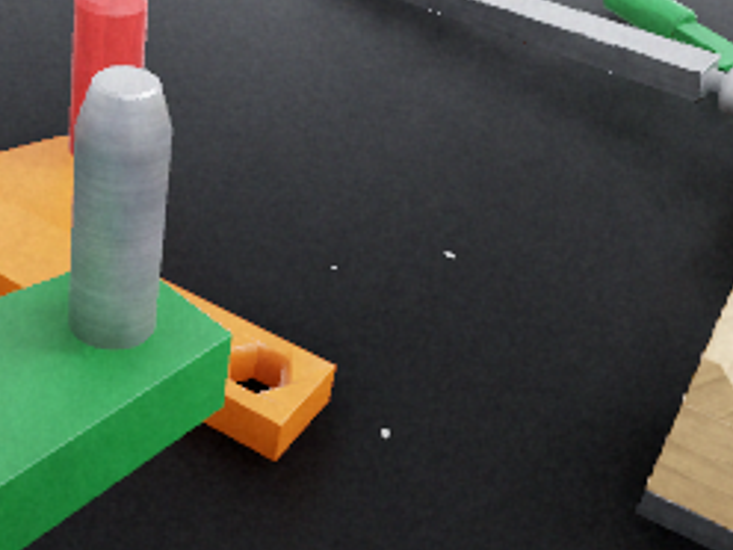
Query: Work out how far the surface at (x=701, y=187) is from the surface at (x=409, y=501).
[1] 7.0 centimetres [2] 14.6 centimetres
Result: 2
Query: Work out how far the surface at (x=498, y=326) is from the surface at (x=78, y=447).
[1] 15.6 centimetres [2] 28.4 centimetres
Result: 1
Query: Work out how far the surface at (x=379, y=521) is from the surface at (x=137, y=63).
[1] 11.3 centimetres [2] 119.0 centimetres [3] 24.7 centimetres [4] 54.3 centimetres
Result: 1
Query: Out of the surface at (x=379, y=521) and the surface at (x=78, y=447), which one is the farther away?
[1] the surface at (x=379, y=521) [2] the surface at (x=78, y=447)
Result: 1
